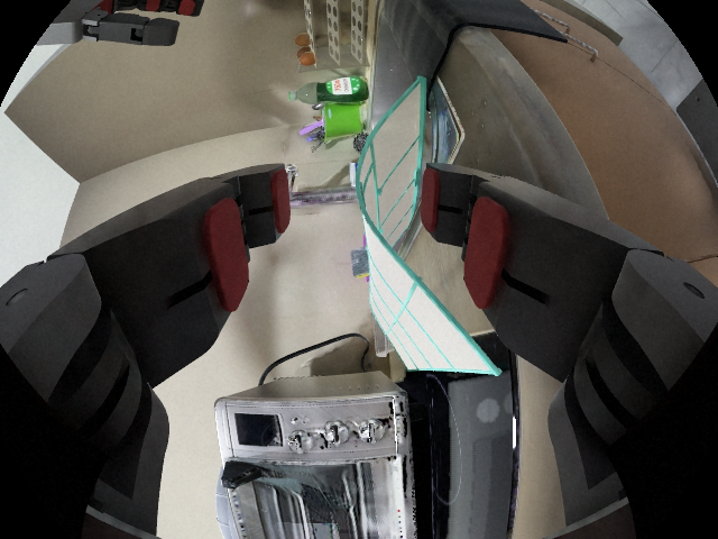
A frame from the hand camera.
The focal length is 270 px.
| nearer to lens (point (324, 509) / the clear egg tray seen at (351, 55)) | point (324, 509) |
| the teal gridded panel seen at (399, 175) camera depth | 303 mm |
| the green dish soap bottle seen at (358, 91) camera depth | 683 mm |
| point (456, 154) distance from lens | 202 mm |
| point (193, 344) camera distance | 65 mm |
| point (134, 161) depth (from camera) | 890 mm |
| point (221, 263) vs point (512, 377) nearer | point (221, 263) |
